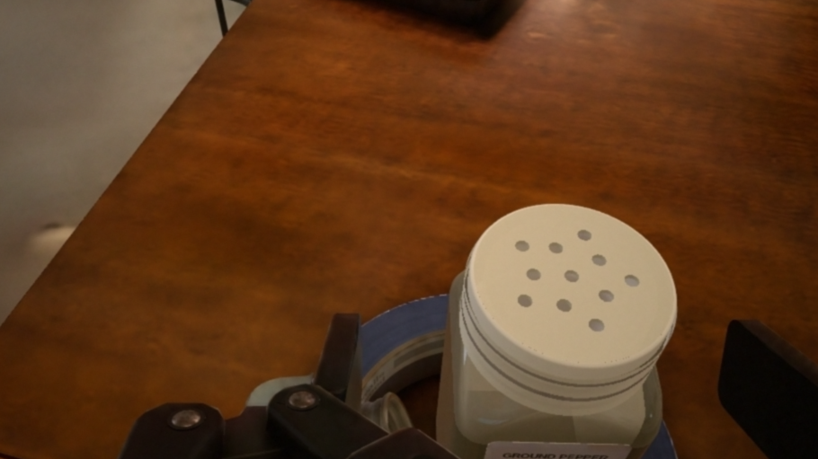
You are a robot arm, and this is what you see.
Input: In which lateral direction, left or right, does the spot at (803, 95) sit relative to the gripper?
Output: right
Input: How much should the hand move in the plane normal to the approach direction to point right at the spot at (387, 155) (m)?
Output: left 0.040, up 0.020
Input: In the direction the gripper is pointing, how far off is the spot at (803, 95) (m)?
Output: 0.184
Input: Which way, up or down in the wrist camera picture, should the jaws move so they point straight at the spot at (803, 95)?
Output: up
